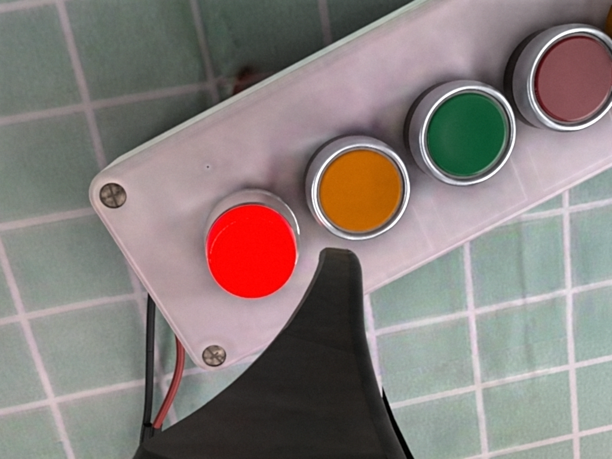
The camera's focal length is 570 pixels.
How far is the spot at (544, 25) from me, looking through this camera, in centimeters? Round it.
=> around 15 cm
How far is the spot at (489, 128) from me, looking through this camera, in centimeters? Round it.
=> around 15 cm
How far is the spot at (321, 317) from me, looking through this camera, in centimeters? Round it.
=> around 8 cm
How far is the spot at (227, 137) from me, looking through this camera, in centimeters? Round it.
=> around 15 cm
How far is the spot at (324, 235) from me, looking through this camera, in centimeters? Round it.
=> around 16 cm
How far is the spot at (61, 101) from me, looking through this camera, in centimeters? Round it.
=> around 20 cm
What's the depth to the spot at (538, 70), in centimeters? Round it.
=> around 14 cm
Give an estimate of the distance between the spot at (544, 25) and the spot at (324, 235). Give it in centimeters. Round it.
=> around 8 cm
